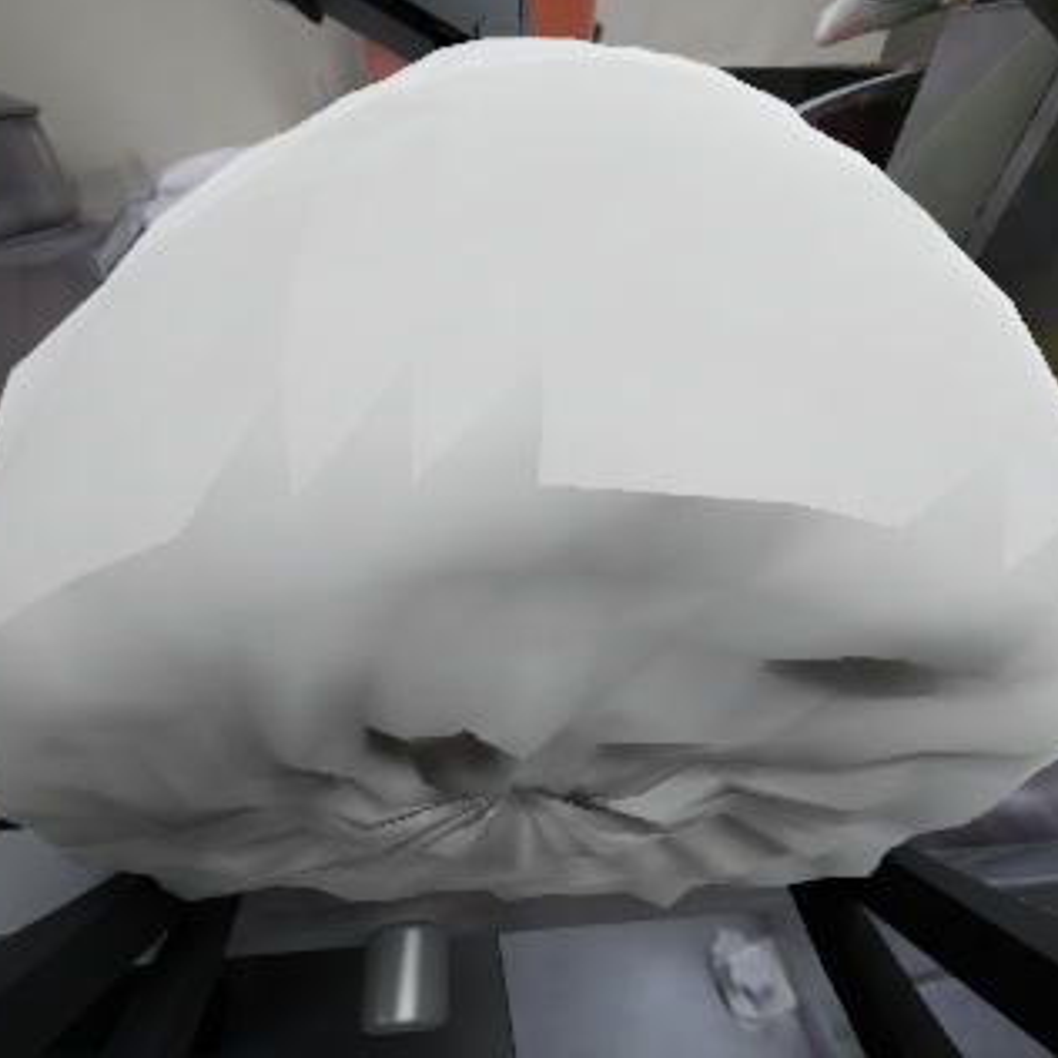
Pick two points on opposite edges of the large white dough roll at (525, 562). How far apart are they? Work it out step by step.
Real span: about 12.2 cm
Edge pixels: (521, 896), (533, 37)
Apparent span = sqrt((533 - 521)^2 + (896 - 37)^2) = 859 px
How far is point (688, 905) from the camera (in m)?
0.133
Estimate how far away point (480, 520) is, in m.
0.031
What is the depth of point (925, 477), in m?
0.032
